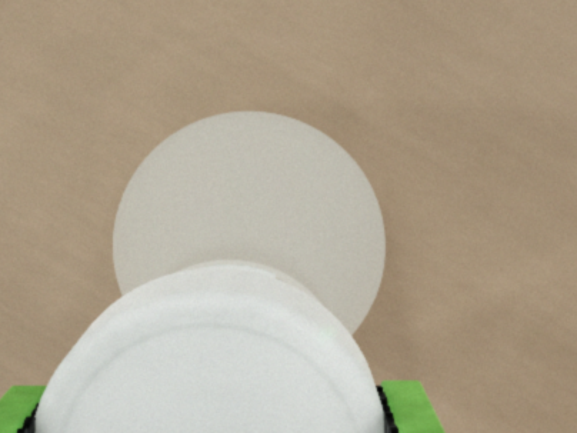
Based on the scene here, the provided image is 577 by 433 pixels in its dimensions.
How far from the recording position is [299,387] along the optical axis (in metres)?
0.121

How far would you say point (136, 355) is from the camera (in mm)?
120

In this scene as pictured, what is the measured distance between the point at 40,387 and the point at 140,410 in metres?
0.021

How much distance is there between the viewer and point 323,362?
0.120 m

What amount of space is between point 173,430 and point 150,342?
14 mm

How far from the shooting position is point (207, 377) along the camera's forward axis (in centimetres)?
12.1

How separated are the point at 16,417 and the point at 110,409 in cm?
1.4

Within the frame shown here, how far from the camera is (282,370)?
0.397ft

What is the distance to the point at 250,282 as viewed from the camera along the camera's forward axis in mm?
128

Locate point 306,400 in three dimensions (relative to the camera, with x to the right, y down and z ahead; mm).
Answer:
(3, 27, 122)

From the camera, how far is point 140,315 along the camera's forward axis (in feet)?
0.391

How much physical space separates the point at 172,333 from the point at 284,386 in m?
0.018

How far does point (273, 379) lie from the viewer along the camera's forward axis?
12.1cm

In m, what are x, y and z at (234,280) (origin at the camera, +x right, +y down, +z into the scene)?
(-0.008, 0.010, 0.127)

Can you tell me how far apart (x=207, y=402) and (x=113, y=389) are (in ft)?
0.045

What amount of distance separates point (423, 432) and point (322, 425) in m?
0.016

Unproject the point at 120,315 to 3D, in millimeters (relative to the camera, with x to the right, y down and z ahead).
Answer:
(-24, 14, 120)

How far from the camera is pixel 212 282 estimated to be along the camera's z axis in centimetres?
12.5
